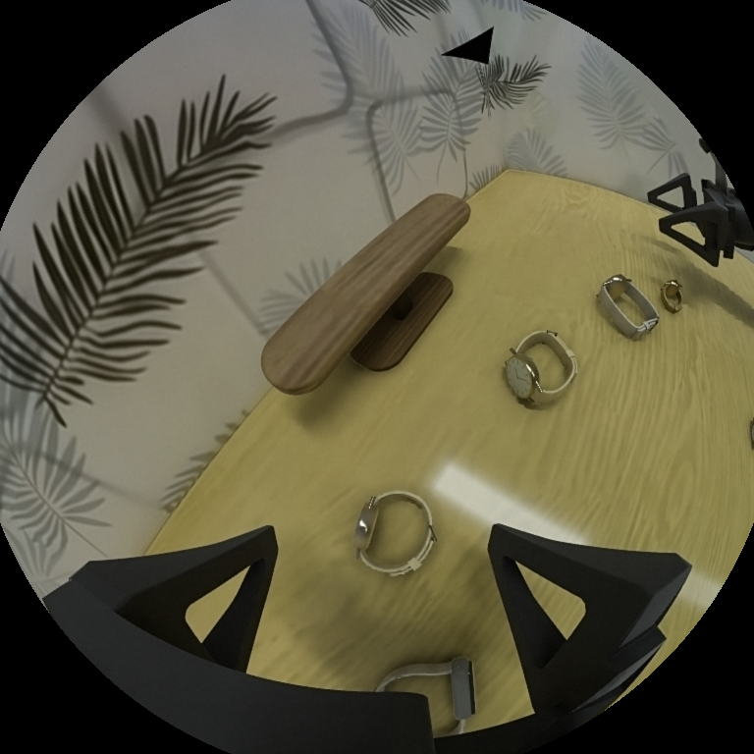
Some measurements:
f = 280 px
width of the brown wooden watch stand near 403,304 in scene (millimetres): 89
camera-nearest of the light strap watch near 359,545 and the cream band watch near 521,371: light strap watch
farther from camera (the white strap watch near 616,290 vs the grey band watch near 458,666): white strap watch
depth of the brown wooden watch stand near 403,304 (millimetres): 244
